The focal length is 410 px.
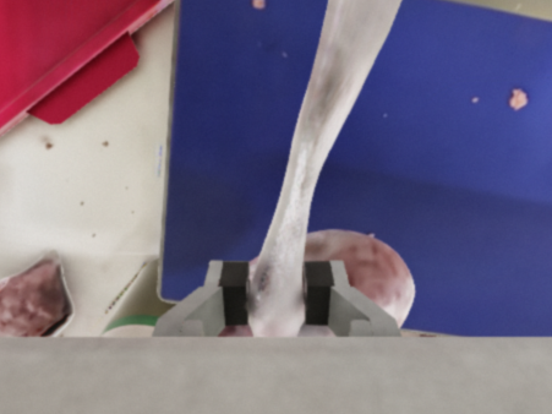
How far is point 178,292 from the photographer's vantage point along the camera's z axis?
0.947ft

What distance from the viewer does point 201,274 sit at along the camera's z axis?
28.2cm

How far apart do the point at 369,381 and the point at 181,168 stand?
18.3cm

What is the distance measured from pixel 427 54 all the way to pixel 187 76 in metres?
0.130

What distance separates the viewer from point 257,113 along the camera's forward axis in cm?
23.3

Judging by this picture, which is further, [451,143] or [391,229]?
[391,229]

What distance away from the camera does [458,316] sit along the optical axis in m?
0.303

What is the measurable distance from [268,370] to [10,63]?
33.2cm

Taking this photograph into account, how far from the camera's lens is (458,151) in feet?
0.805

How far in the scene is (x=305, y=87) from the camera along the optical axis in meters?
0.227

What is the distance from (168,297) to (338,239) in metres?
0.155

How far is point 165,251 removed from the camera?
0.897 ft

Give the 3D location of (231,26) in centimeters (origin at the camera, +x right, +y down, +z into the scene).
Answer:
(-2.3, -9.4, 21.3)

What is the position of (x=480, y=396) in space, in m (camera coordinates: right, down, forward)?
(0.045, 0.042, 0.091)

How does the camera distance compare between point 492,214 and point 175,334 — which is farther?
point 492,214

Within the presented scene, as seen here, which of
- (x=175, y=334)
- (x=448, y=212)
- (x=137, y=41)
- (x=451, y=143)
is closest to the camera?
(x=175, y=334)

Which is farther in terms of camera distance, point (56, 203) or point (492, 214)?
point (56, 203)

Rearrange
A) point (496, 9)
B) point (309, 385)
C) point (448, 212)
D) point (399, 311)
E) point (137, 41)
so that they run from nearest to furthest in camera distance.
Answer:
point (309, 385) → point (399, 311) → point (496, 9) → point (448, 212) → point (137, 41)

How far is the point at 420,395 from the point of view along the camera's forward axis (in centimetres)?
9.1

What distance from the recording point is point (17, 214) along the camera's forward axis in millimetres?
392

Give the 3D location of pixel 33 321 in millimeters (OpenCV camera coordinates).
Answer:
(-233, 110, 395)

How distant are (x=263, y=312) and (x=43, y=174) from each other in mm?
316

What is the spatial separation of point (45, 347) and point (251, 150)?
16.2 centimetres
